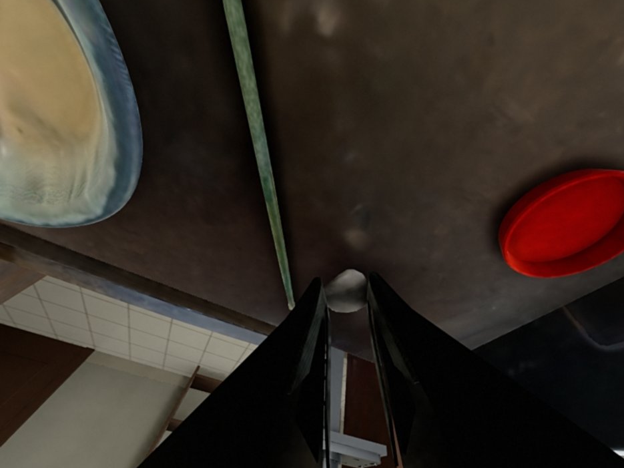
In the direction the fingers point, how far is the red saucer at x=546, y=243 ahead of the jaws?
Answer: 0.007 m.
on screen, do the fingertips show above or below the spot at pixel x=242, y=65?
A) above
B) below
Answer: B) below
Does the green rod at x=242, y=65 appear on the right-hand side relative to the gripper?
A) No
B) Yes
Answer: A) No
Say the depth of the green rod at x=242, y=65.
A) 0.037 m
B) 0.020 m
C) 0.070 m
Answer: C) 0.070 m
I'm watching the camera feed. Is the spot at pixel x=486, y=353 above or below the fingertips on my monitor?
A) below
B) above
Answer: A) below
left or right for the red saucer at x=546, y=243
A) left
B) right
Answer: B) right
